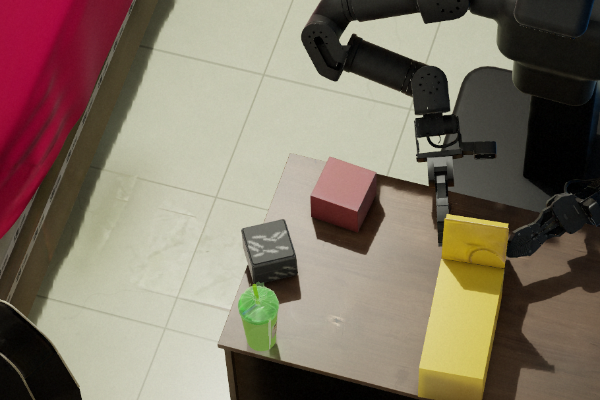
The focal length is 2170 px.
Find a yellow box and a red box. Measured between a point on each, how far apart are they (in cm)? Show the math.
Yellow box: at (461, 306), depth ≈ 448.7 cm
Red box: at (349, 188), depth ≈ 468.0 cm
Gap in the image plane ≈ 34.6 cm
Depth gap = 468.0 − 448.7 = 19.3 cm
Distance = √(gap in the image plane² + depth gap²) = √(34.6² + 19.3²) = 39.6 cm
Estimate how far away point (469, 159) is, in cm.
536.1
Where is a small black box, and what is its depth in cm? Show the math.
Position in the image: (261, 256)
Edges: (262, 223), (276, 279)
Size in the image = √((276 − 262)² + (279 − 223)²) = 58 px
Real size ≈ 12.4 cm
Depth = focal length × real size ÷ size in the image = 2170 × 12.4 ÷ 58 = 463.9 cm
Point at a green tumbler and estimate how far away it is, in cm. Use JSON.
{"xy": [261, 298], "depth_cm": 444.4}
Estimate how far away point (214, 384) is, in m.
5.423
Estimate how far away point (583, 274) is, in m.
4.665
